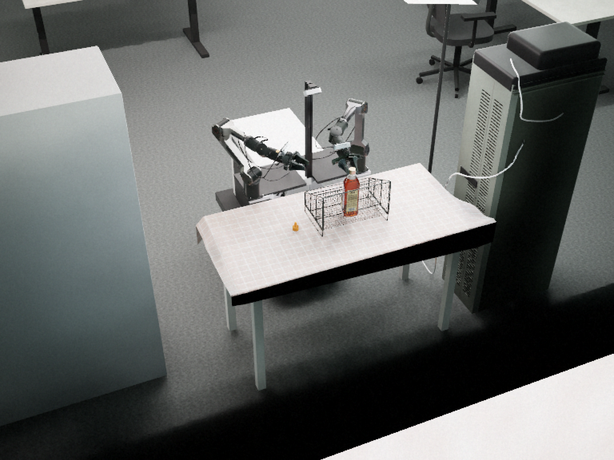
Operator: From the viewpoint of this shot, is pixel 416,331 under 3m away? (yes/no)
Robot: no
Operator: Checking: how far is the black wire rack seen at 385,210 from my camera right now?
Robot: It's 3.9m away.
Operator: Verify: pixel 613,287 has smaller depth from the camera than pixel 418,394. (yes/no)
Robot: no
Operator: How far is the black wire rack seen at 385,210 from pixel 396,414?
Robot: Looks like 1.0m.
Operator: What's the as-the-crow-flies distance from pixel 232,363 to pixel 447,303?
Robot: Around 1.2m, point to point.
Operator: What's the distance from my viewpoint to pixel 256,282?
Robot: Roughly 3.6m from the viewpoint.
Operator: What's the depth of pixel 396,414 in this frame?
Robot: Looks like 3.9m.
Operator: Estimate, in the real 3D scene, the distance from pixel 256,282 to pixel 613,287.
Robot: approx 2.3m
